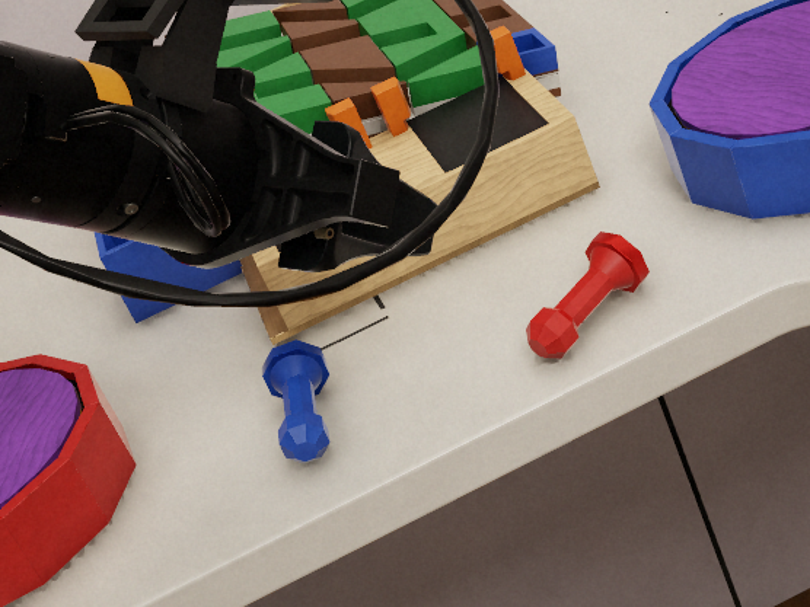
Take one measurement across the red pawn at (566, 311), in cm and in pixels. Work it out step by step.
Physical span ≈ 6.4 cm
Opposite edges: (530, 348), (632, 246)
Span in the image = sqrt((632 - 530)^2 + (348 - 246)^2) = 144 px
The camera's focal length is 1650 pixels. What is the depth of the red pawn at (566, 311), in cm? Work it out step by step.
Depth = focal length * physical span / span in the image = 1650 * 6.4 / 144 = 73.3 cm
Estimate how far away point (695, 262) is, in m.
0.73
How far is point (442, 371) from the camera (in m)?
0.73
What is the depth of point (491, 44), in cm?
48.6
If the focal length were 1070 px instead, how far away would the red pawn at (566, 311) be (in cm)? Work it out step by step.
Depth = focal length * physical span / span in the image = 1070 * 6.4 / 144 = 47.6 cm
